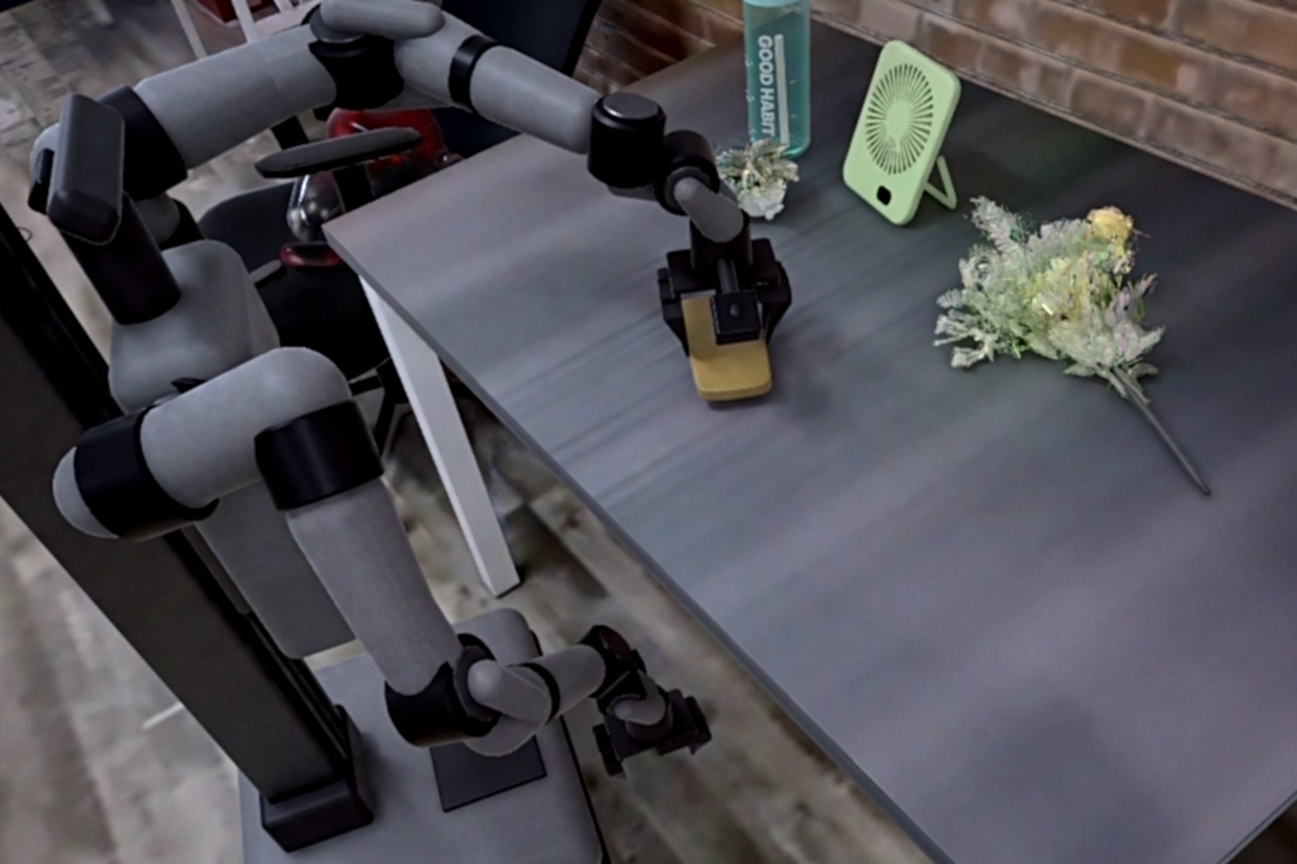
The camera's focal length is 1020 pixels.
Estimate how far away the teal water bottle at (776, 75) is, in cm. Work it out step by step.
Physical size ≈ 7.4 cm
Opposite edges: (747, 75), (808, 75)
Apparent size = 808 - 747 = 61 px
Depth = focal length × physical size / apparent size = 1020 × 7.4 / 61 = 123.7 cm
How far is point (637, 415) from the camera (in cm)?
102.5
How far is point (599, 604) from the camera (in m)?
1.847
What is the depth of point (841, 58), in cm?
146.3
